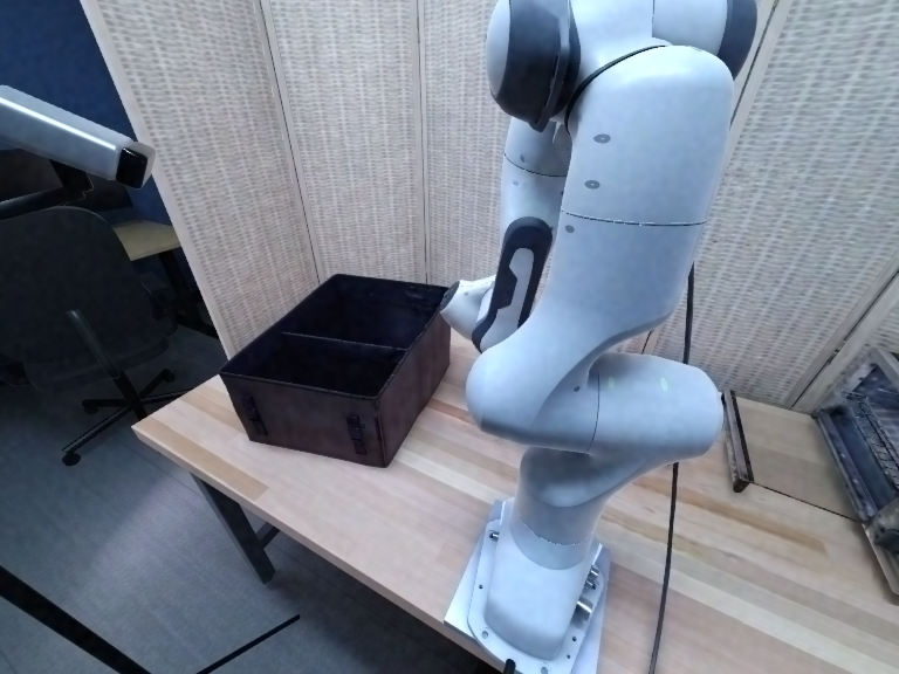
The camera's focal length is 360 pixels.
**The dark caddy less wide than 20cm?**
Nope.

